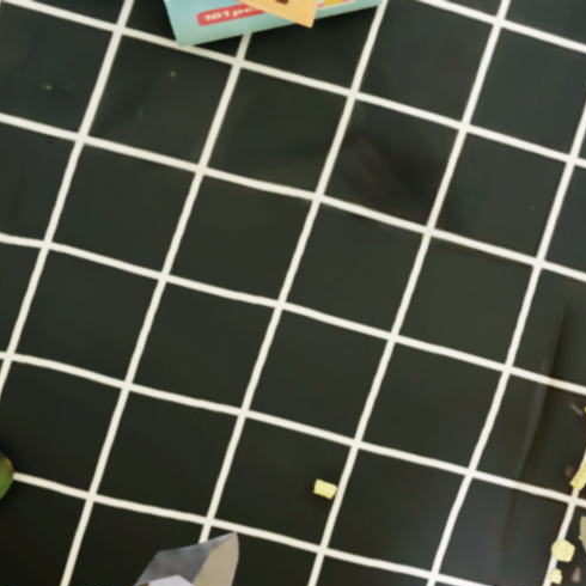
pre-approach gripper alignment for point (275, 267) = 4.5 cm left; 6.9 cm up.
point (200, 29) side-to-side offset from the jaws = 7.0 cm left.
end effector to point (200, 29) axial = 9.5 cm.
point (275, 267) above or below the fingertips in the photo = Above.
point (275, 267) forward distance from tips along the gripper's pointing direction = 10.1 cm.
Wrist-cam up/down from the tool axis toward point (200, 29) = Up.
